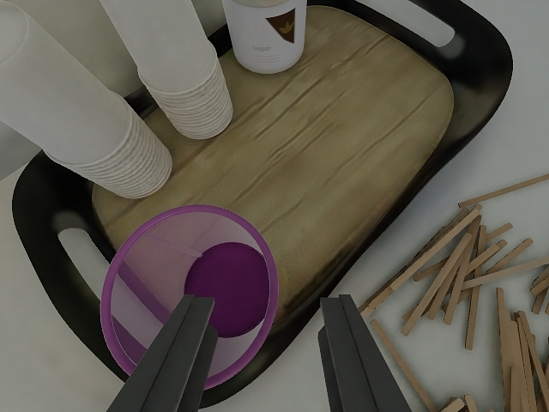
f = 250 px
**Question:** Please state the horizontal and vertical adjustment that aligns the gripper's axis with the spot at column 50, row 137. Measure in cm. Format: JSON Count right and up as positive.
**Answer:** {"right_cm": -13.5, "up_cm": 6.7}

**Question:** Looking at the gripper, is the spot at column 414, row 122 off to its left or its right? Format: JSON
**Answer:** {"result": "right"}

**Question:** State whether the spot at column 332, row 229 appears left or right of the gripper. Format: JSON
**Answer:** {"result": "right"}

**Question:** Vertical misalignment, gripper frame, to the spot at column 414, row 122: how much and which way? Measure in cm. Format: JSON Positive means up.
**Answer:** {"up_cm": 7.4}

